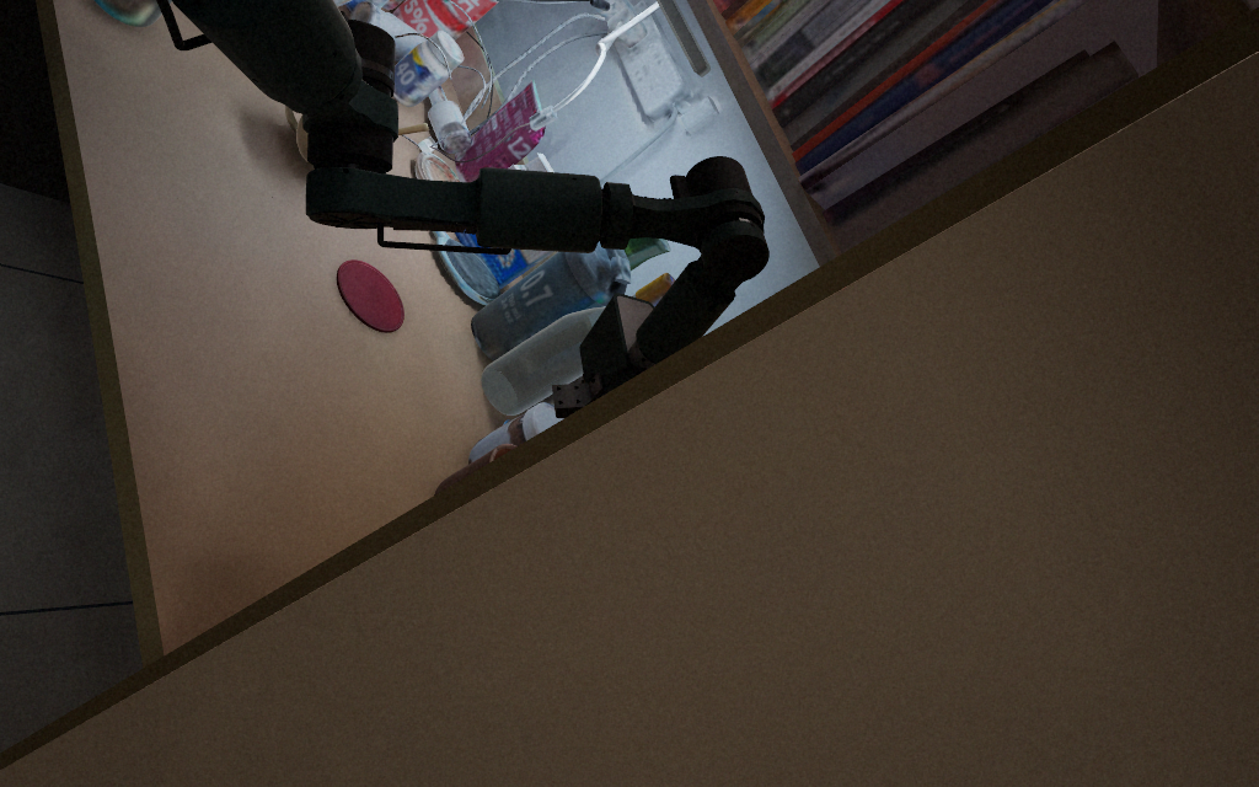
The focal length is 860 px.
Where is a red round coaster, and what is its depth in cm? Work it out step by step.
Pixel: (357, 293)
Edge pixels: (339, 265), (400, 327)
Apparent span = √((400 - 339)² + (327 - 265)²) = 87 px
True span ≈ 9.4 cm
Depth = focal length × true span / apparent span = 860 × 9.4 / 87 = 92.9 cm
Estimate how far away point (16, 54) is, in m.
1.31
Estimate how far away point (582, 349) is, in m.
0.83
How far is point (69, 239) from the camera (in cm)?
157.3
